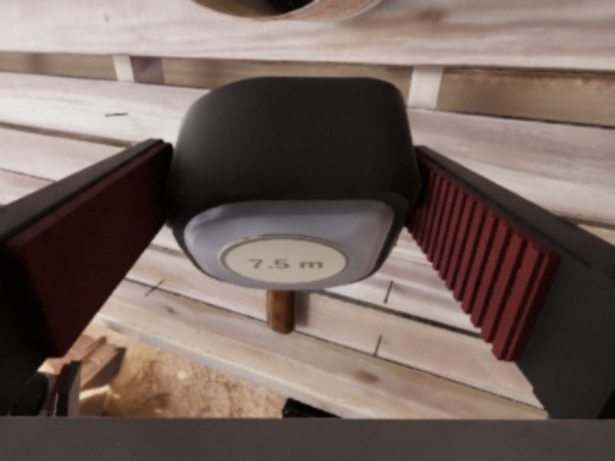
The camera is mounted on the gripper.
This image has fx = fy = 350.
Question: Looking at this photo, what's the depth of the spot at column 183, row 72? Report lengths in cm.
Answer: around 47.6 cm

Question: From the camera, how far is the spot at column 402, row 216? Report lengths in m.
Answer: around 0.098 m

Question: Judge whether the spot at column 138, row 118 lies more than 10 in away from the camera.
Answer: yes

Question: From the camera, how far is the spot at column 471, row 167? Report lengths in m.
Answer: around 0.299 m

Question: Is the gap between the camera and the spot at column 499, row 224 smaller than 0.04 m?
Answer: no

